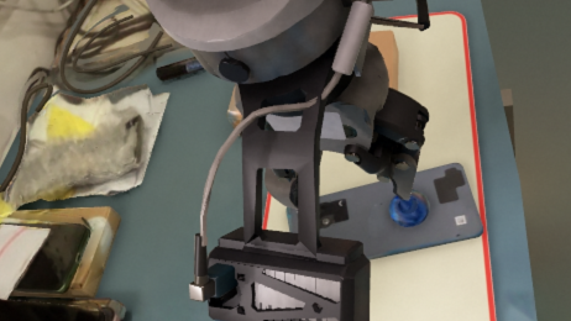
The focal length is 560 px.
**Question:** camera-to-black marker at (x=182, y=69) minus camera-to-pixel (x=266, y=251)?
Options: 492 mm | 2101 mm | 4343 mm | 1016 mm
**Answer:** 492 mm

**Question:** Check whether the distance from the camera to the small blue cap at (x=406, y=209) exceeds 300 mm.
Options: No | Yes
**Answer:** Yes

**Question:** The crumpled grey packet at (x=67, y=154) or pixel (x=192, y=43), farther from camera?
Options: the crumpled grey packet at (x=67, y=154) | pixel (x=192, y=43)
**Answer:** the crumpled grey packet at (x=67, y=154)

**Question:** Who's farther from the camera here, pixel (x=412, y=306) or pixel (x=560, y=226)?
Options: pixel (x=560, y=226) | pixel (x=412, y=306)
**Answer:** pixel (x=560, y=226)

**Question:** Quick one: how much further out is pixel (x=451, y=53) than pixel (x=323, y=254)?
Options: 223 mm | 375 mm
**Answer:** 375 mm

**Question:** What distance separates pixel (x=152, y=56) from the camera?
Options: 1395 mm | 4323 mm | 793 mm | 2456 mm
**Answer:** 793 mm

